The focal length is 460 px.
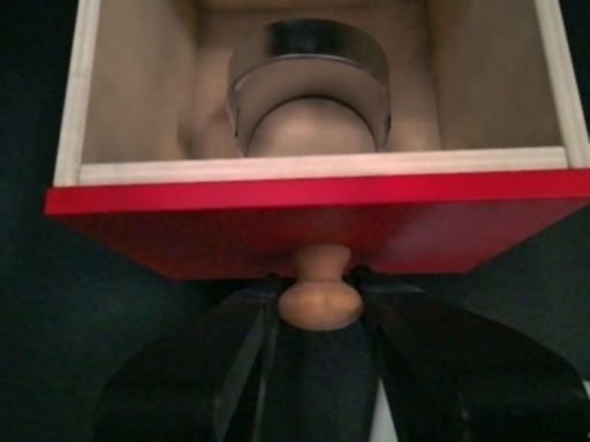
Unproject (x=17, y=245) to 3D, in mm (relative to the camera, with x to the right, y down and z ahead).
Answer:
(-120, 11, 199)

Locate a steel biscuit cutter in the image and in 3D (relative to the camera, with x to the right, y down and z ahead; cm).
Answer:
(305, 71), at (0.4, -5.8, 17.8)

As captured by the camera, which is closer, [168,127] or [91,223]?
[91,223]

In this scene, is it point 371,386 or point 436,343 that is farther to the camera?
point 371,386

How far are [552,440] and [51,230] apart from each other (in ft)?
0.648

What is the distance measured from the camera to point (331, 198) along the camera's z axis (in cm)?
9.3

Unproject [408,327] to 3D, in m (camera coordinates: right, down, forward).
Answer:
(0.024, 0.022, 0.095)

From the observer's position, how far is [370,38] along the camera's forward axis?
125 mm

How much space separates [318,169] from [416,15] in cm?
14.5

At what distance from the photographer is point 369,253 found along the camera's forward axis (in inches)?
5.44

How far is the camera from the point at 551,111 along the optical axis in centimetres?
9.9

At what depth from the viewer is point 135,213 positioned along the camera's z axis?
0.095 meters

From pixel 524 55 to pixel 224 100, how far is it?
122mm

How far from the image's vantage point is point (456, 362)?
0.076m

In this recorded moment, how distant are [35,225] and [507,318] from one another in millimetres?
202

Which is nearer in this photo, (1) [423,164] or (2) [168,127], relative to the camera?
(1) [423,164]

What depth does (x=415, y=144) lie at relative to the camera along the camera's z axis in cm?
18.7

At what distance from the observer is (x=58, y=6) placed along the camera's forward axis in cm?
23.2
